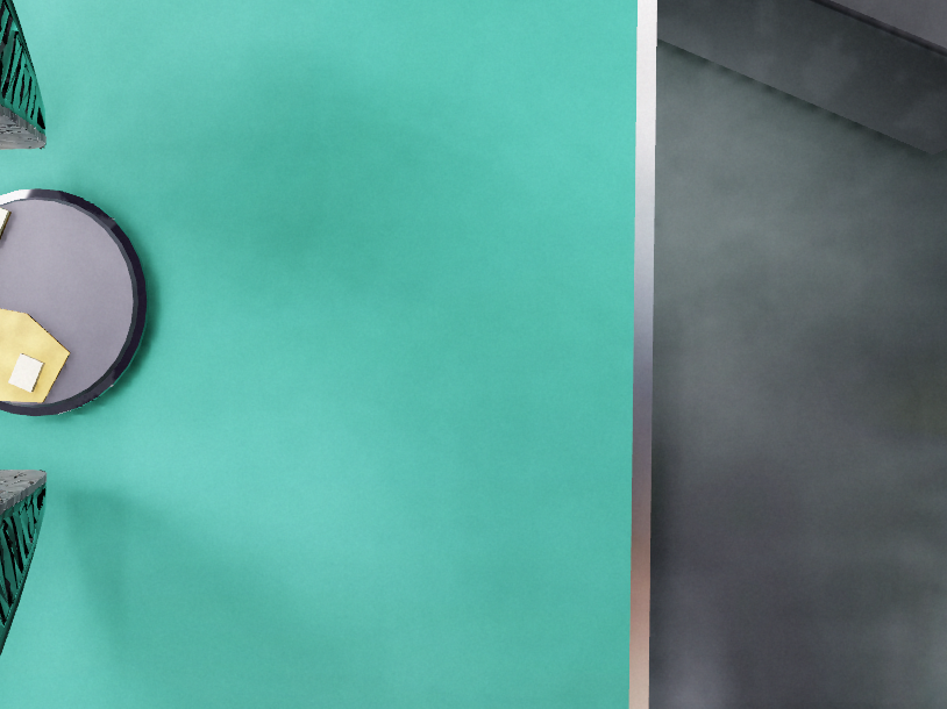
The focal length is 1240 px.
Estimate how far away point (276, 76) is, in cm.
20.0
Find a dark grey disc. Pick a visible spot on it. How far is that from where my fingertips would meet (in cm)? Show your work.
Where the fingertips would meet: at (26, 308), depth: about 19.5 cm
Dark grey disc: at (33, 266), depth: about 19.9 cm
Forward = object depth - fingertip depth = 19.9 - 19.5 = 0.4 cm
Right of the fingertips: about -0.1 cm
Down from the fingertips: about -0.7 cm
Total distance = sqrt(forward^2 + right^2 + down^2) = sqrt(0.4^2 + (-0.1)^2 + (-0.7)^2) = 0.8 cm
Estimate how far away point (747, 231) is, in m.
0.93
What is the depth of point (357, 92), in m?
0.20
